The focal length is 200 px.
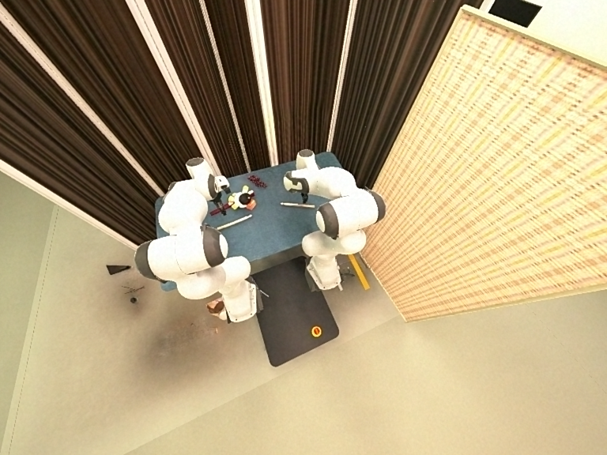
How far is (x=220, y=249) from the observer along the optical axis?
529 millimetres

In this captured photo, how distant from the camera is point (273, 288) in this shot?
1706 millimetres

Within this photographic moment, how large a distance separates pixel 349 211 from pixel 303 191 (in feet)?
0.852

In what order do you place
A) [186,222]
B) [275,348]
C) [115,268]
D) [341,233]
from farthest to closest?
[115,268], [275,348], [341,233], [186,222]

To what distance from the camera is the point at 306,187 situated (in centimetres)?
75.5

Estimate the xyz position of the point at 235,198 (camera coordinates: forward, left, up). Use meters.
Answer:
(1.372, 0.464, 0.196)

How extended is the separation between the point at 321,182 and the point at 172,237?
1.502ft

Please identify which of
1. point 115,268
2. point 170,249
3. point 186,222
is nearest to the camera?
point 170,249

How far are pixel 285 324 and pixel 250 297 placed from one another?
65.2 cm

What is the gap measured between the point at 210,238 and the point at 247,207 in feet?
3.018

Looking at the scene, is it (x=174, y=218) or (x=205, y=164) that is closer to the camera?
(x=174, y=218)

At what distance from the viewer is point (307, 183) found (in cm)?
74.9

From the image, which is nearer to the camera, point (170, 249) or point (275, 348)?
point (170, 249)

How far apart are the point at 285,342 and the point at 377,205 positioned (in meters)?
1.351

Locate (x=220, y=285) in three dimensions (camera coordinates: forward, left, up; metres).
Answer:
(0.661, 0.272, -0.190)

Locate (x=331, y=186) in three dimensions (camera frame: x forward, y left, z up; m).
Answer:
(0.621, -0.086, 0.127)

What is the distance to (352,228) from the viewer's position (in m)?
0.601

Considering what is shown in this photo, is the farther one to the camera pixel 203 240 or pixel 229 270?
pixel 229 270

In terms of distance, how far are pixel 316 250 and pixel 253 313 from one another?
0.529m

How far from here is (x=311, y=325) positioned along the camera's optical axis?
1574mm

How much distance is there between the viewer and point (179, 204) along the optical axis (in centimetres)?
53.4

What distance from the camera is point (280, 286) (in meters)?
1.717

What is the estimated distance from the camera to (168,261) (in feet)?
1.615
